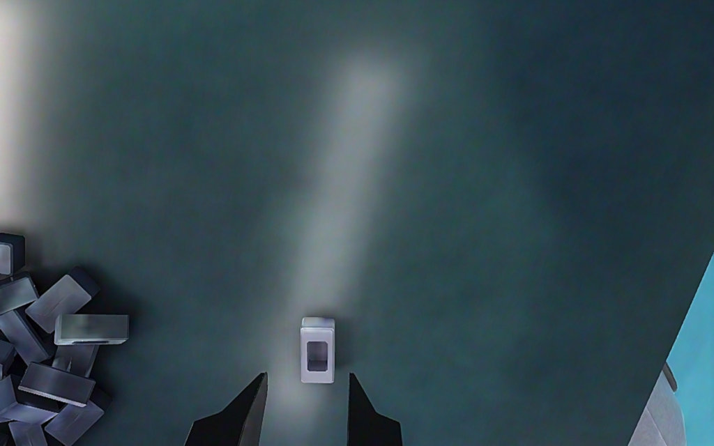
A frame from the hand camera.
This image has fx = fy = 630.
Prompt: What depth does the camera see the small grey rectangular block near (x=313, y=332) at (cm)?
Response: The small grey rectangular block near (x=313, y=332) is at a depth of 19 cm.

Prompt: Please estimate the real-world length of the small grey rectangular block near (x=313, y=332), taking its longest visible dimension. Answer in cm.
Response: From one end to the other, the small grey rectangular block near (x=313, y=332) is roughly 2 cm.

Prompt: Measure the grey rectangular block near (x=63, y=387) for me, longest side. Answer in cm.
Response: Tip to tip, the grey rectangular block near (x=63, y=387) measures about 2 cm.

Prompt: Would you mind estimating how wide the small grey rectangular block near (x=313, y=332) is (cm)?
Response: To grasp the small grey rectangular block near (x=313, y=332), the gripper must open about 1 cm.

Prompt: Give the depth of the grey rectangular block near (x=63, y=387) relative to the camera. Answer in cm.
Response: The image puts the grey rectangular block near (x=63, y=387) at a depth of 19 cm.

